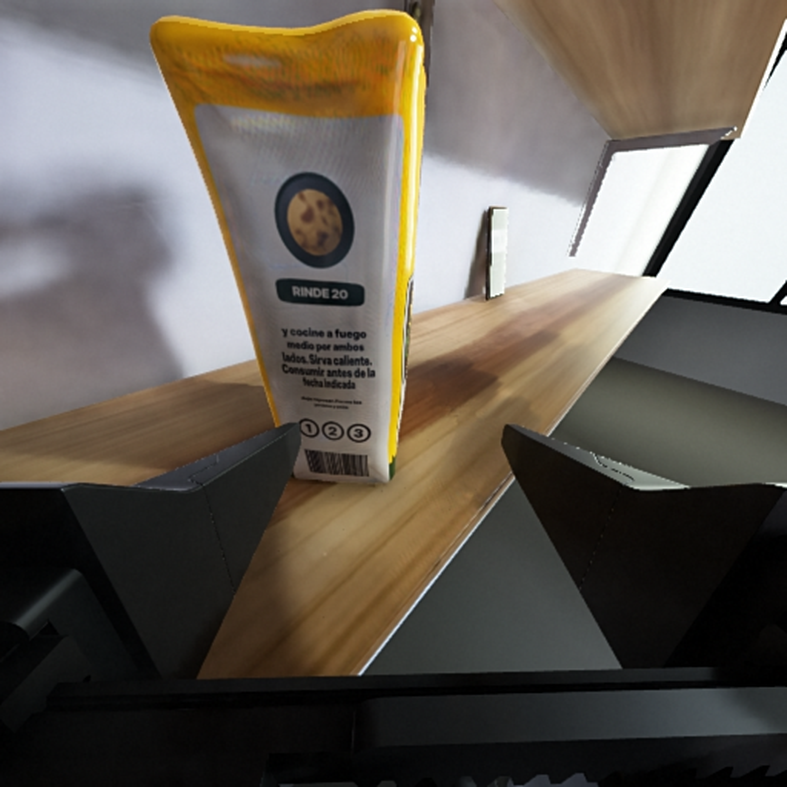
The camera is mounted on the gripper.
How much should the hand move in the plane normal to the approach direction to point right at the food pack at (311, 275)? Measure in inches.
=> Left: 1.4 inches / up: 2.5 inches
The food pack at (311, 275) — how far ahead of the fingertips along the approach axis? Measure in inches.
=> ~0.4 inches
I'm trying to aim at the spot at pixel (136, 211) — tell me the sideways and up/down shift. Measure in inches.
=> Left: 7.8 inches / up: 4.6 inches
How far is the spot at pixel (200, 360) from me, looking through this camera? Measure in inches.
=> ~10.6 inches
Would a 2.5 inches advance of the TCP along its approach vector fall short of the spot at pixel (0, 94)? Reply YES or NO.
=> YES
What's the remaining forward stroke to the spot at pixel (136, 211)? Measure in inches.
=> ~5.6 inches
alignment move for the spot at pixel (0, 94)? Measure in inches.
=> Left: 8.9 inches / up: 6.5 inches
